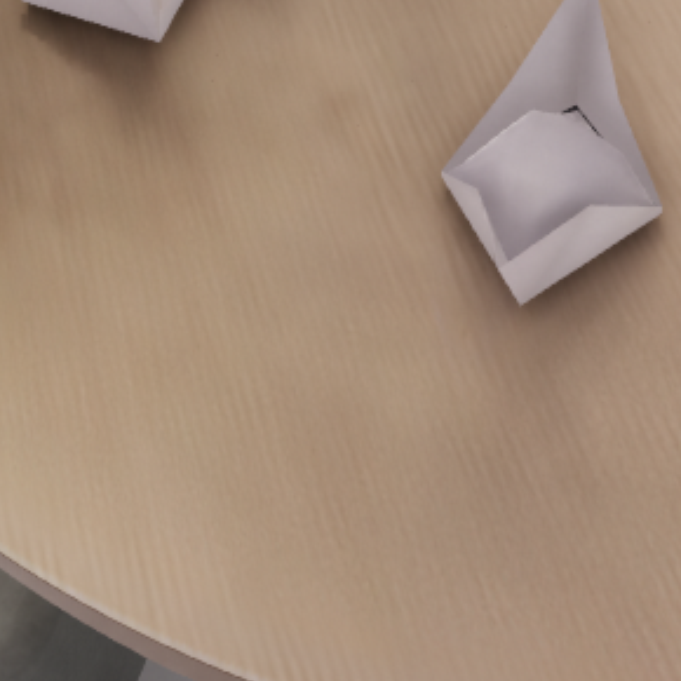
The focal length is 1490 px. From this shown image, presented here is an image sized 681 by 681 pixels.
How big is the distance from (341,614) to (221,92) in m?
0.183

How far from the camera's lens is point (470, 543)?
392 millimetres

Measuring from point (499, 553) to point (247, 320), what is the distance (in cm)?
10.2

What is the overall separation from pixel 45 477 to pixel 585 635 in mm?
153

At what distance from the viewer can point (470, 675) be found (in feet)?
1.227

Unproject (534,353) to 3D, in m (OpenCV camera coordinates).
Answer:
(0.054, 0.003, 0.418)

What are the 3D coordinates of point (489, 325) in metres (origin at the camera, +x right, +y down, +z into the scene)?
(0.042, -0.004, 0.424)

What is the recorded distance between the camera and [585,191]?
0.421 metres

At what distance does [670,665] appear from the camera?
369 millimetres

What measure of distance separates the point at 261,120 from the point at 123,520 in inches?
5.52

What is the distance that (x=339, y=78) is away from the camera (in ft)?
1.570

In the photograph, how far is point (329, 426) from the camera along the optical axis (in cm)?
41.5

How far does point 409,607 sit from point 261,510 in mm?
49

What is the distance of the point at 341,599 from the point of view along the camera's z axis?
38.8 centimetres

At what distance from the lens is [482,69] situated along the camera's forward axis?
1.550 ft

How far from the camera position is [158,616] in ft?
1.288

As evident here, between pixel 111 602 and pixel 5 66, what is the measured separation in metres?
0.200

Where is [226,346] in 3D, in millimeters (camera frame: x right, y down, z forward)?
(-33, 2, 432)
